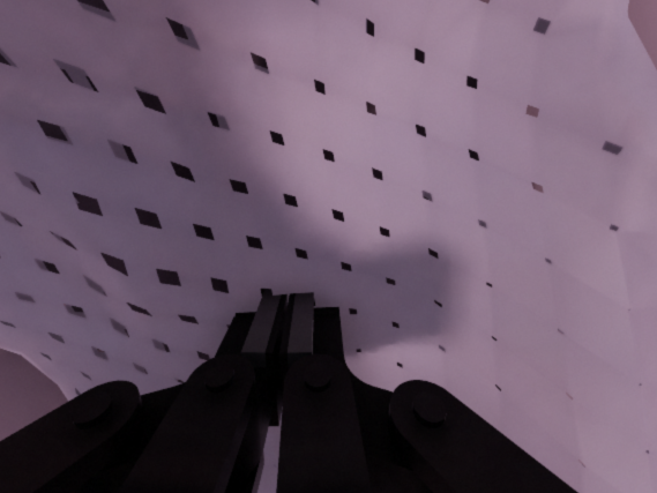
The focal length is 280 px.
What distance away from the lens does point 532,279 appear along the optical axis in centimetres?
6.7

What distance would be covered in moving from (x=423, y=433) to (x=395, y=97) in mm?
65

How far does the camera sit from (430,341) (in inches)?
3.24

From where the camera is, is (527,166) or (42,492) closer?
(42,492)

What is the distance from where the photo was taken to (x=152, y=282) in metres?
0.07

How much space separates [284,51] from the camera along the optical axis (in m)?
0.05

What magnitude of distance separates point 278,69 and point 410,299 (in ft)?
0.21

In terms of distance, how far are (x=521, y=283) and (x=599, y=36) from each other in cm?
5.2

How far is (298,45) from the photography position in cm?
5.1

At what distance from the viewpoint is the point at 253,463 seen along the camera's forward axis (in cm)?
5.8

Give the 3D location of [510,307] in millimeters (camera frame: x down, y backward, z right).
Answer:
(14, -71, 45)

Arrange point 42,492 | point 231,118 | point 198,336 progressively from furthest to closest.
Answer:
point 198,336
point 231,118
point 42,492

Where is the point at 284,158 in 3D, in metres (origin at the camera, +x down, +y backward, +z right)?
(-0.022, -0.066, -0.011)

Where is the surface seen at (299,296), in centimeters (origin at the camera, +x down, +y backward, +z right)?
(1.3, -7.7, -0.8)

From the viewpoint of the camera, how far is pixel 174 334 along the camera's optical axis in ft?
0.26

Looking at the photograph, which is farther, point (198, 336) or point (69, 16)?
point (198, 336)

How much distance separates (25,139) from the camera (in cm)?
6.0

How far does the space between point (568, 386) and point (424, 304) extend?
36mm

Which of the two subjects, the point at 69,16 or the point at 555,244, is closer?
the point at 69,16

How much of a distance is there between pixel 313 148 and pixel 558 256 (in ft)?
0.20

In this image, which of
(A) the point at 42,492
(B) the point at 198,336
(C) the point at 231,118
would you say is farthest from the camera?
(B) the point at 198,336

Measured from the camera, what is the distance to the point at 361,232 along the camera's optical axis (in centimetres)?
7.4

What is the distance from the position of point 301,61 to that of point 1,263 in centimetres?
9.6
